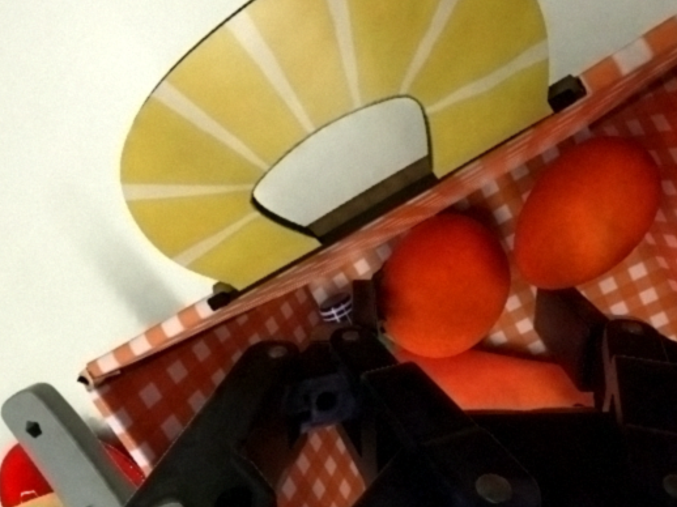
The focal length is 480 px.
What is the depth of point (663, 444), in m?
0.074
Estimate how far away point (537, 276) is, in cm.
13.5
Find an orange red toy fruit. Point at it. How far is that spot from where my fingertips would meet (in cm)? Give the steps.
Where the fingertips would meet: pixel (452, 298), depth ≈ 16.8 cm
Orange red toy fruit: pixel (458, 289), depth ≈ 14.7 cm
Ahead = object depth - fingertip depth = 14.7 - 16.8 = -2.1 cm
Right of the fingertips ≈ -0.3 cm
Down from the fingertips ≈ -0.5 cm
Distance = √(ahead² + right² + down²) = √((-2.1)² + (-0.3)² + (-0.5)²) = 2.2 cm
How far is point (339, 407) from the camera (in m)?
0.119
